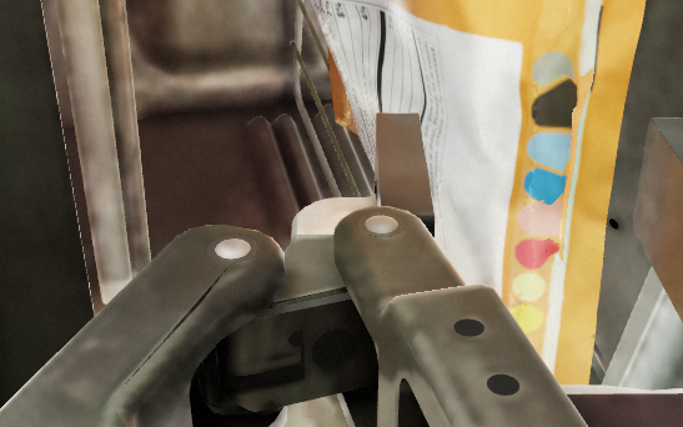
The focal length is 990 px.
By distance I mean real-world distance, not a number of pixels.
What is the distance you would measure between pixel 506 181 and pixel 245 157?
0.777 feet

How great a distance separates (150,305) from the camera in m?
0.11

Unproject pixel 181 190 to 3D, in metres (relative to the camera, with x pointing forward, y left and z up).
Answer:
(0.381, 0.061, 0.009)

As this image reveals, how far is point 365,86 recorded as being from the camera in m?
0.21

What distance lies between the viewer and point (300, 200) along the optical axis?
1.243ft

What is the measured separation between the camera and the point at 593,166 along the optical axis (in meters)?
0.17

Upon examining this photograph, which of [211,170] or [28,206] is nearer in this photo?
[28,206]

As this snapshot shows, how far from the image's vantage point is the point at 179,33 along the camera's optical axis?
397mm

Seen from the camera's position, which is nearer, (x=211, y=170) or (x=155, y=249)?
(x=155, y=249)

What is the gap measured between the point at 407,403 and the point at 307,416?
214 mm

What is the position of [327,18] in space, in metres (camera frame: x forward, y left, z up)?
(0.210, 0.003, 0.041)

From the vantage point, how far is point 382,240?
4.73 inches

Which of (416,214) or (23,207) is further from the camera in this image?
(23,207)

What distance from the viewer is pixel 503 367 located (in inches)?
3.57

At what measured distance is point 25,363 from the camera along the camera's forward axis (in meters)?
0.22

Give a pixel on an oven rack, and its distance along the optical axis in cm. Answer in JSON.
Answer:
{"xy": [296, 68], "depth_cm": 41.1}

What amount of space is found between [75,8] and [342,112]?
3.29 inches

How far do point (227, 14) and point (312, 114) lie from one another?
0.05 metres
